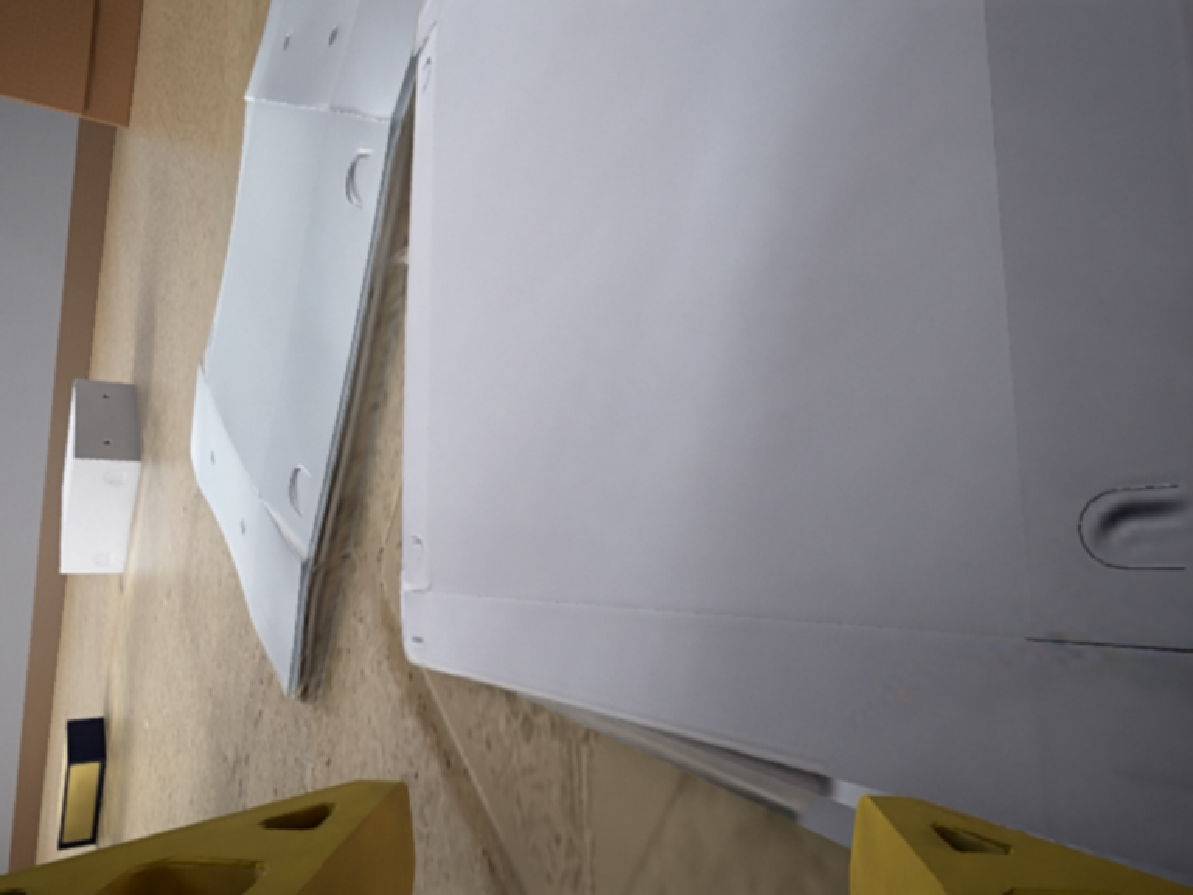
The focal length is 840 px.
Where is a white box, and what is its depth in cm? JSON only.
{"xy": [109, 480], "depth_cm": 112.5}
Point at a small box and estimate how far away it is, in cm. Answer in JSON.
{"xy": [84, 777], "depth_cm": 122.8}
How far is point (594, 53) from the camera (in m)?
0.209
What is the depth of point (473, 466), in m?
0.253
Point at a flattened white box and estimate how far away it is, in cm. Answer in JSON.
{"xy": [292, 177], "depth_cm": 44.2}
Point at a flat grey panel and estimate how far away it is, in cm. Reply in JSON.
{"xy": [811, 779], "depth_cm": 14.3}
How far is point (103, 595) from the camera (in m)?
1.483
